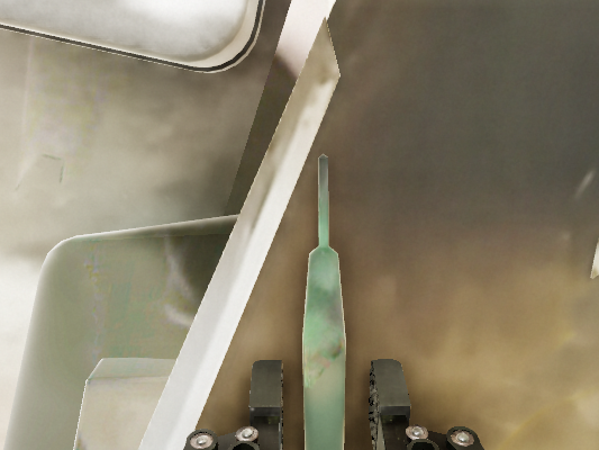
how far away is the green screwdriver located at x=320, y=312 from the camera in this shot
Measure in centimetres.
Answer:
about 16.8 centimetres
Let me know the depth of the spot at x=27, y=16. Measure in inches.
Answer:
about 24.3 inches
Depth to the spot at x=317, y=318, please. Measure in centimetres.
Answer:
about 16.8 centimetres
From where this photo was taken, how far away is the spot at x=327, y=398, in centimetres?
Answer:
about 17.2 centimetres
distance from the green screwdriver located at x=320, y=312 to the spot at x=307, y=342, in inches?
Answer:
about 0.4 inches
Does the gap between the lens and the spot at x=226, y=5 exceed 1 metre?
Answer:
no
